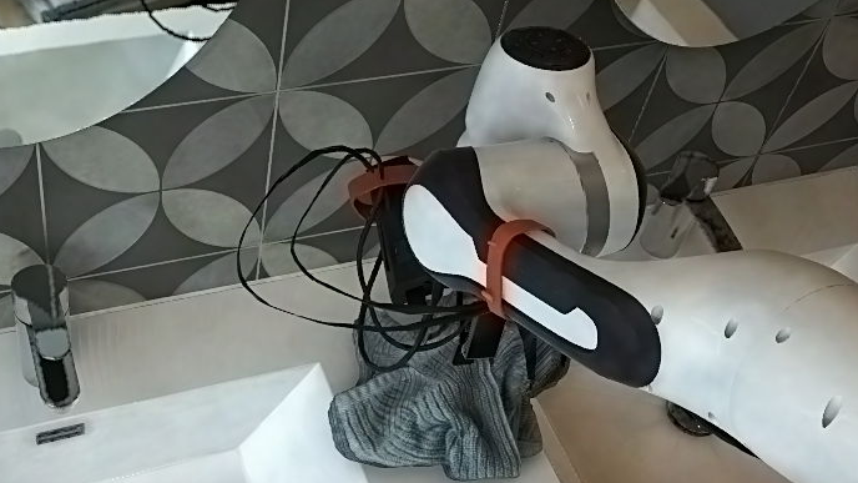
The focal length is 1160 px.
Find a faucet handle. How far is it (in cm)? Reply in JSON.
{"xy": [30, 302], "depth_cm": 106.9}
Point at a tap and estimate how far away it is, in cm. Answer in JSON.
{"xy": [671, 219], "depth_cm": 139.3}
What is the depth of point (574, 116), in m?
0.832
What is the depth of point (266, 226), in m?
1.254
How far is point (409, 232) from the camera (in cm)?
82.5
